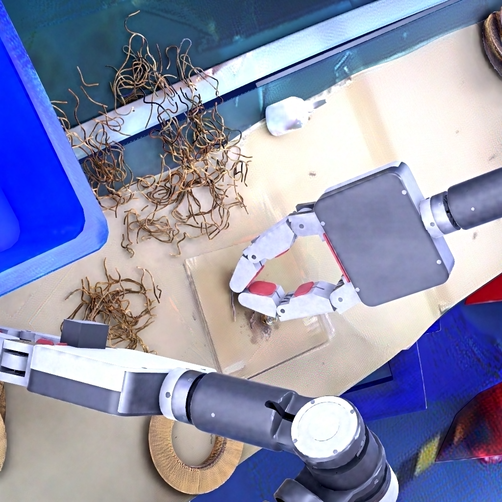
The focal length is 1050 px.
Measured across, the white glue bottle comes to 0.04 meters.
